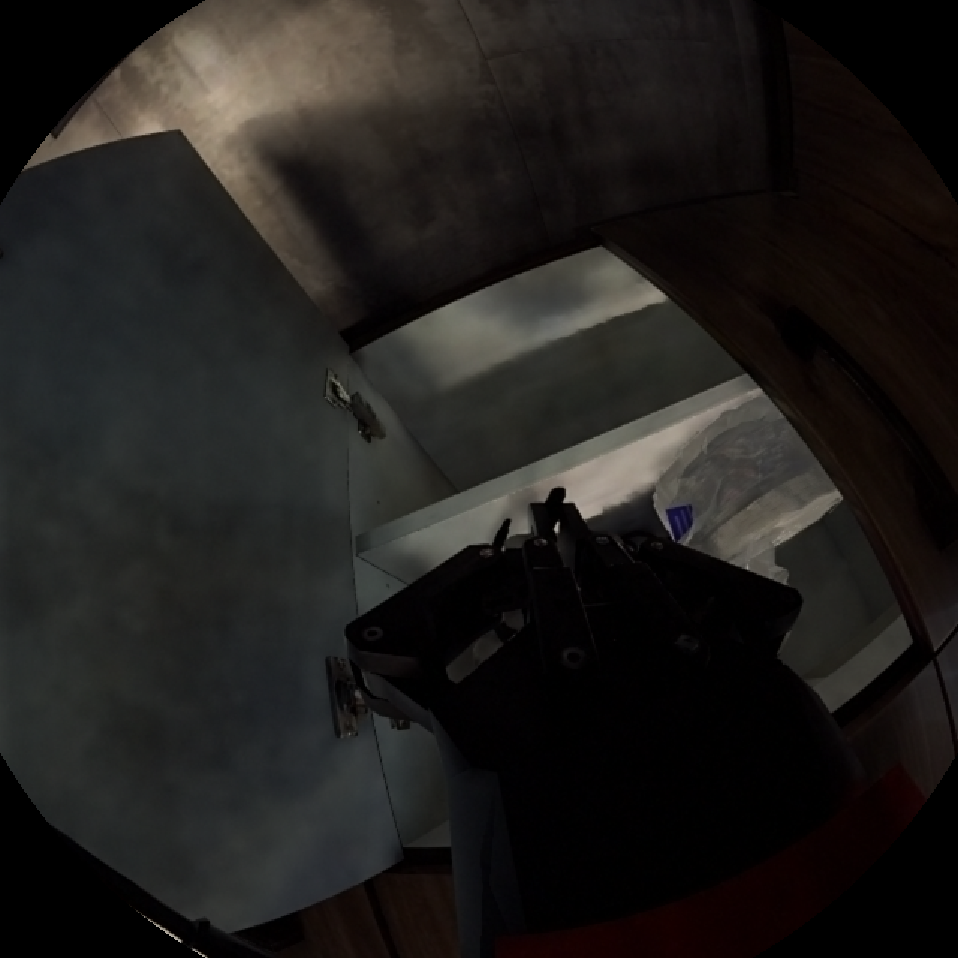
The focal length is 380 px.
Q: teleop check: sideways distance from claw to the dark wood cabinet door at x=858, y=413, in cm?
A: 25.8 cm to the right
Q: What's the depth to the dark wood cabinet door at x=858, y=413, in cm?
A: about 18.3 cm
